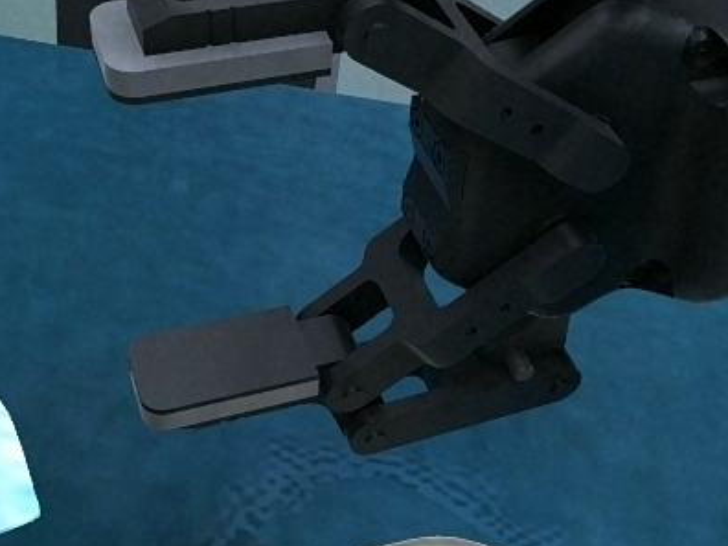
Length of the straight line joining pixel x=245, y=328 and pixel x=438, y=405? (in mm) 49
Judging from the image, how far is pixel x=524, y=197 from pixel x=557, y=243? (in mm) 13
Not the pixel distance, the real one: how far is pixel x=539, y=15 from pixel x=175, y=375? (in mm) 106
Of pixel x=708, y=157 and pixel x=438, y=405, is the latter farther from the camera? Yes.
distance from camera to pixel x=175, y=375? (in mm) 263
